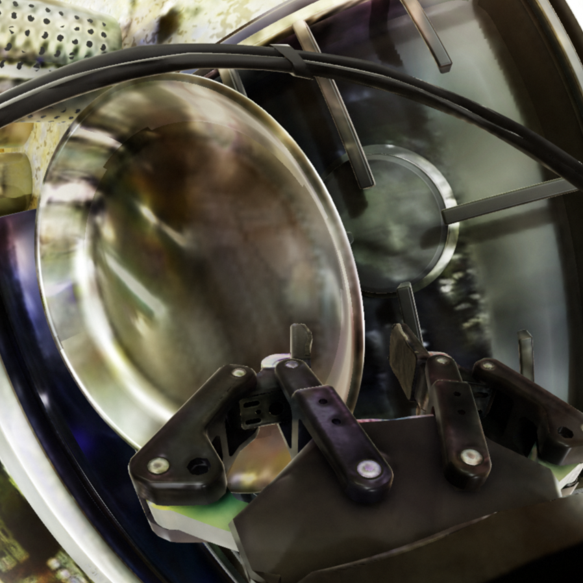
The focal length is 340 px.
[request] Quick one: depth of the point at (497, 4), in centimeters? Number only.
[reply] 12.8
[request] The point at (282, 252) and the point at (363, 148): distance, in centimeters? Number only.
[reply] 8.8
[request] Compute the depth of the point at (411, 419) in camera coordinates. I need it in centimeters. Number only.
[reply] 9.1
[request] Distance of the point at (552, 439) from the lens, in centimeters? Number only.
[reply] 7.2
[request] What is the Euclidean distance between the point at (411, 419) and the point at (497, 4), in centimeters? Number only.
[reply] 22.9
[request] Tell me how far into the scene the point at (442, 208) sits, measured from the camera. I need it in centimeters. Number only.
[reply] 18.4
